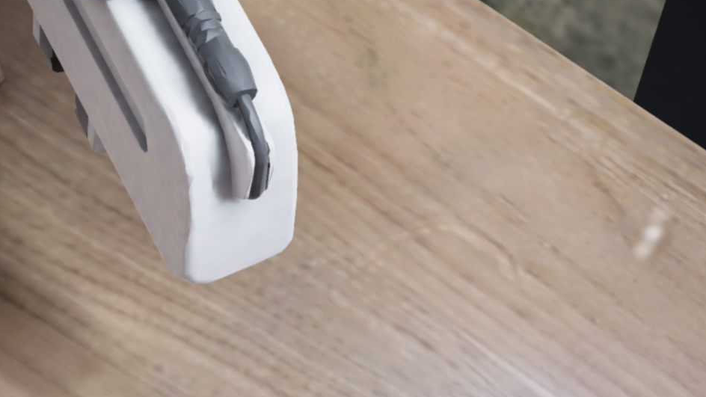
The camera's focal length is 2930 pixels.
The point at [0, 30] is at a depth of 1.01m.
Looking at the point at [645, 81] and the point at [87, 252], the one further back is the point at [645, 81].
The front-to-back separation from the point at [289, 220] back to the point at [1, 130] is 0.17m.
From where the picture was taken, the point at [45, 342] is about 0.96m away.
